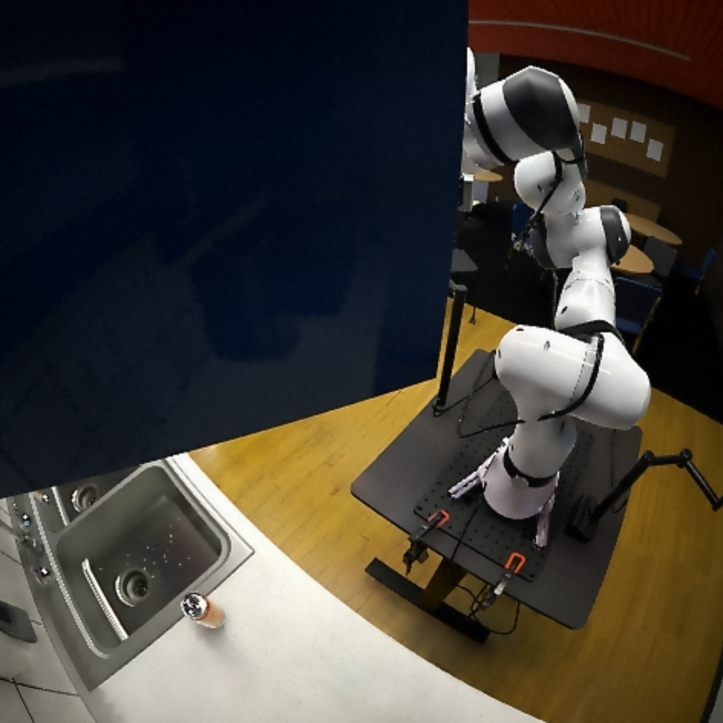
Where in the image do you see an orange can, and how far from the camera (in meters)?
[213, 611], 0.525 meters

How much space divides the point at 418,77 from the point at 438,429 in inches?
32.70

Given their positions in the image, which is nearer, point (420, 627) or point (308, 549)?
point (420, 627)

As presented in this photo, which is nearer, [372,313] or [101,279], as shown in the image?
[101,279]

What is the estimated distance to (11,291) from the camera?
11.7 centimetres

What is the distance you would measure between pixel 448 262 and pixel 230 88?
0.15m

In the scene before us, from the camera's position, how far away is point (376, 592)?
1.34 meters

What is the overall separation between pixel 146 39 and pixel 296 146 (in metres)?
0.09

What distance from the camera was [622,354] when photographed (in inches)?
16.97

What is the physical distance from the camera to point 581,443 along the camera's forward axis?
81.0cm

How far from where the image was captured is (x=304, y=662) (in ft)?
1.69

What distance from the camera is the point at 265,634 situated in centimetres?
55.4

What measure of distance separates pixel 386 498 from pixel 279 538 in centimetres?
105.7

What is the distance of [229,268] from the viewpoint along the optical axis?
0.17m

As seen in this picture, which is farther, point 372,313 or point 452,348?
point 452,348

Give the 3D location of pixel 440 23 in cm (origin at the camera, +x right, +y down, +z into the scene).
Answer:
(3.6, -16.3, 11.8)

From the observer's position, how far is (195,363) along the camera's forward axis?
0.19m

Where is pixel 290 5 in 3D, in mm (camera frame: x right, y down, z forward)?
(-31, -147, 96)
